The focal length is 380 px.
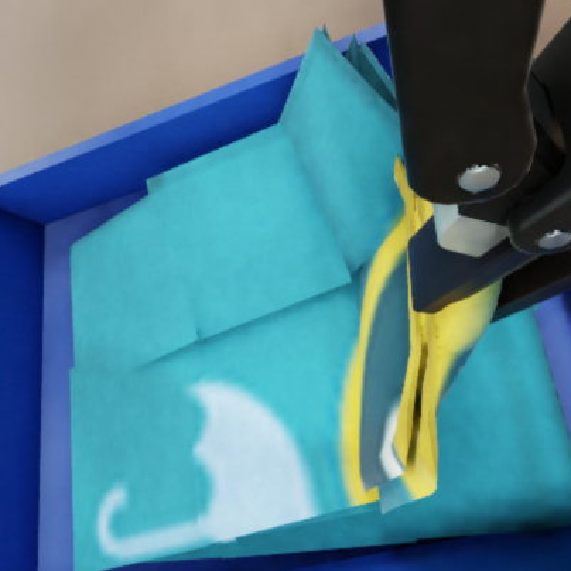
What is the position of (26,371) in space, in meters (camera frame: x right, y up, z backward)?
(-0.131, -0.044, -0.230)

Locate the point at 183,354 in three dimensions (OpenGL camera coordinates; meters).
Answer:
(-0.041, -0.030, -0.179)

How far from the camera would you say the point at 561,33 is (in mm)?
45

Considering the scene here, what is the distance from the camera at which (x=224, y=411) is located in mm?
163

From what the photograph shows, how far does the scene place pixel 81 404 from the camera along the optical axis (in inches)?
7.90

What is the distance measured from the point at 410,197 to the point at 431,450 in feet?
0.228

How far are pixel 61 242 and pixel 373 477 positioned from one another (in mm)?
230

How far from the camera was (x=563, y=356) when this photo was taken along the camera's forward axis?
0.440 feet

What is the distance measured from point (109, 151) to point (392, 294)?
16.6cm

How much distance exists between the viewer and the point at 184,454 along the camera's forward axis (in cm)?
16.7

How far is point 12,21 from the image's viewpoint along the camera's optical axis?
1.149 ft

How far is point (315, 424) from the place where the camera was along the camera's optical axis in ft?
0.479

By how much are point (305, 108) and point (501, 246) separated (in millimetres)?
126

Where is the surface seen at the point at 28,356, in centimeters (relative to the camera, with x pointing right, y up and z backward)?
(-13.1, -3.7, -23.3)

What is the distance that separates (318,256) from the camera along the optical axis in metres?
0.161

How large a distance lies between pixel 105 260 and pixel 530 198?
0.679ft

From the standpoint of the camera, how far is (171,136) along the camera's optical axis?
20.3cm
